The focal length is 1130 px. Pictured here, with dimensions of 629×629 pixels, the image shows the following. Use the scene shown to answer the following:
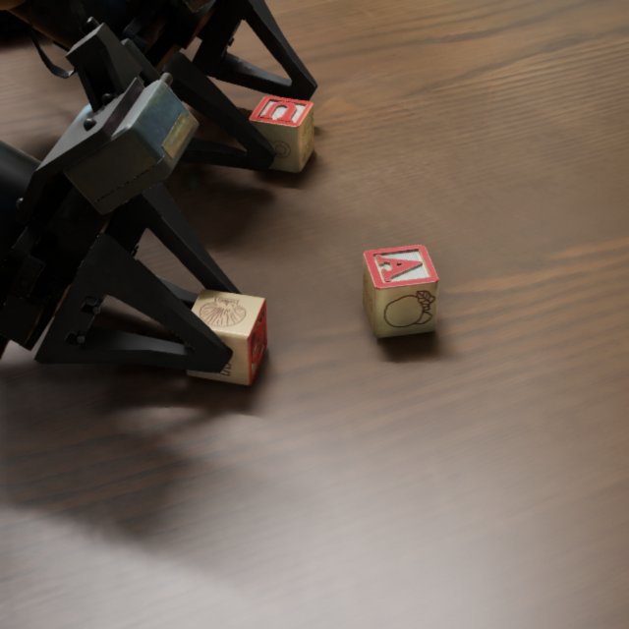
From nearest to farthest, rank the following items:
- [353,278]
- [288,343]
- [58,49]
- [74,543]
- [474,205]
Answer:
[74,543]
[288,343]
[353,278]
[474,205]
[58,49]

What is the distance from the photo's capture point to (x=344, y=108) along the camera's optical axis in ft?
2.313

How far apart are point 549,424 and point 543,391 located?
0.067 ft

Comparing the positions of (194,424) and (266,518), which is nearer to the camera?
(266,518)

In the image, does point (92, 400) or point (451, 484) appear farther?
point (92, 400)

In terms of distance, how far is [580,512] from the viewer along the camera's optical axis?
0.451 meters

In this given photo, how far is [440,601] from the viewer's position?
41.9cm

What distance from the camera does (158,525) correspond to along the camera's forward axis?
0.449 metres

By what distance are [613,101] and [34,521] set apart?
448 mm

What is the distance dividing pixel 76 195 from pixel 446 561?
0.213 meters

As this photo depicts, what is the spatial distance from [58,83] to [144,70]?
297 millimetres

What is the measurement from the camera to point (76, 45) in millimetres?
452

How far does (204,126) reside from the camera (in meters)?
0.691

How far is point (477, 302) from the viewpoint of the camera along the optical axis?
55.5 centimetres

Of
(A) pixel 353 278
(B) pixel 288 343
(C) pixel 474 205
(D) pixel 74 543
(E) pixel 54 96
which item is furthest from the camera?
(E) pixel 54 96

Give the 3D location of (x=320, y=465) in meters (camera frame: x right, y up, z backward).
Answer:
(0.003, -0.063, -0.473)

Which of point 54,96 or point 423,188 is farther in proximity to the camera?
point 54,96

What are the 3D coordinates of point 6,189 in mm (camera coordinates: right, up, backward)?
(-128, 52, -470)

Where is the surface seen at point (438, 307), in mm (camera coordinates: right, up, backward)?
(61, 4, -552)

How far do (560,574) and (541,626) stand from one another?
0.084ft

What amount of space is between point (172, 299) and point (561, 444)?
0.578ft

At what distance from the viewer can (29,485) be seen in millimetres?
467

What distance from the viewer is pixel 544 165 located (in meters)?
0.651
